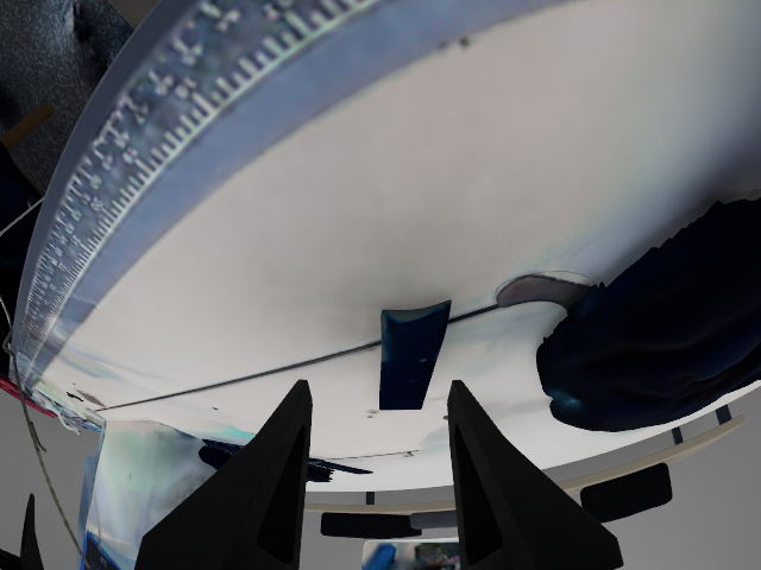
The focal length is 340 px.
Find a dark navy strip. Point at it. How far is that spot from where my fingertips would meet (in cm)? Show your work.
Where the fingertips would meet: at (379, 391), depth: about 11.6 cm
Dark navy strip: at (401, 352), depth: about 12.8 cm
Forward = object depth - fingertip depth = 12.8 - 11.6 = 1.2 cm
Right of the fingertips: about 0.8 cm
Down from the fingertips: about -1.2 cm
Straight-line distance = sqrt(forward^2 + right^2 + down^2) = sqrt(1.2^2 + 0.8^2 + (-1.2)^2) = 1.9 cm
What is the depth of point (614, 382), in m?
0.152
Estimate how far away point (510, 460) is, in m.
0.071
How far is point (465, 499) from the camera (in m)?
0.091
